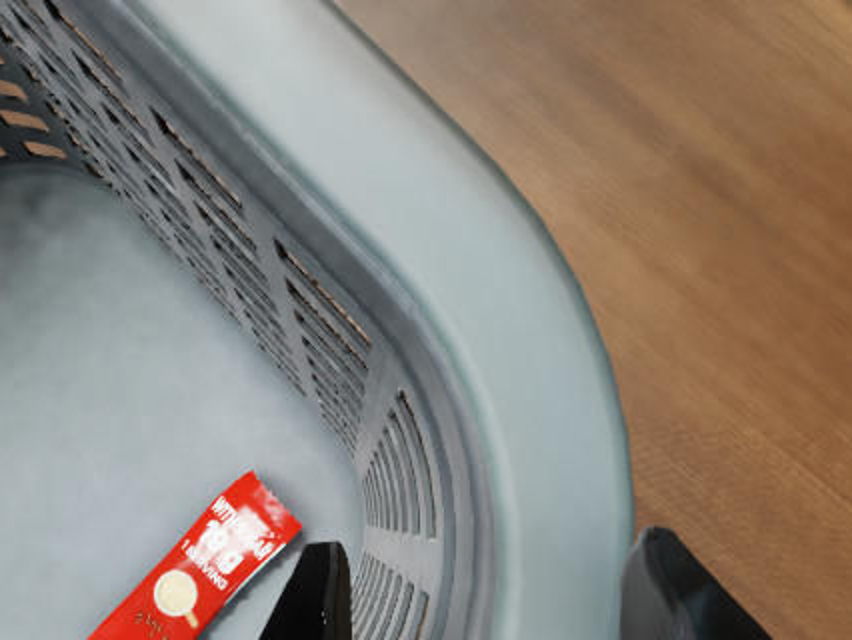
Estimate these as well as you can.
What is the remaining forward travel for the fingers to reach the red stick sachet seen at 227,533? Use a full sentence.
The forward offset of the red stick sachet seen at 227,533 from the gripper's fingertips along the approach axis is 6.7 in.
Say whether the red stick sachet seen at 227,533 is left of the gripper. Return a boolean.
True
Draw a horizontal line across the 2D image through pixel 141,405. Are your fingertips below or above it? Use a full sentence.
In the 2D image, the fingertips are below pixel 141,405.
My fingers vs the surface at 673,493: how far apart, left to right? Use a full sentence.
Relative to the jaws, the side-to-side position of the surface at 673,493 is 3.9 in to the right.
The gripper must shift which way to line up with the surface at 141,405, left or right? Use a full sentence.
In the photo, the surface at 141,405 is found to the left of the gripper.
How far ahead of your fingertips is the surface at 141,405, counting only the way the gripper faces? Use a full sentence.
Along the tool axis, the surface at 141,405 sits beyond the tool tip by 8.4 in.
